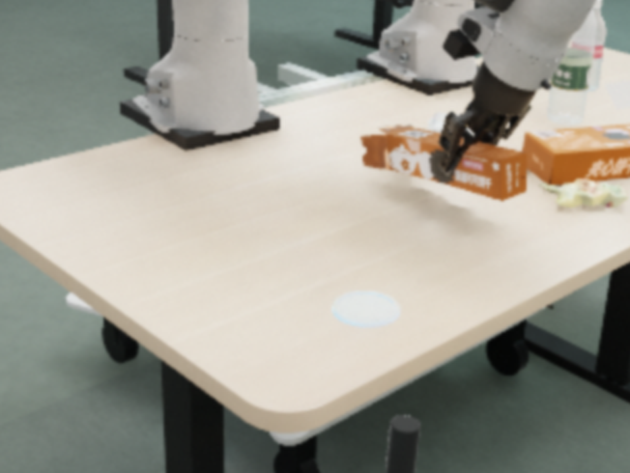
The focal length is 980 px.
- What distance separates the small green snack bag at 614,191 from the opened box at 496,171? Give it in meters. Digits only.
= 0.23
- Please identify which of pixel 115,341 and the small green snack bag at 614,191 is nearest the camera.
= small green snack bag at 614,191
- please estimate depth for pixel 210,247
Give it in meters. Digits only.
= 1.19
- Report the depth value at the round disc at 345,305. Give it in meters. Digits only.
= 1.07
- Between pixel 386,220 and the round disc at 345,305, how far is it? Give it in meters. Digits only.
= 0.23
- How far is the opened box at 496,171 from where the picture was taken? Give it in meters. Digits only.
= 1.19
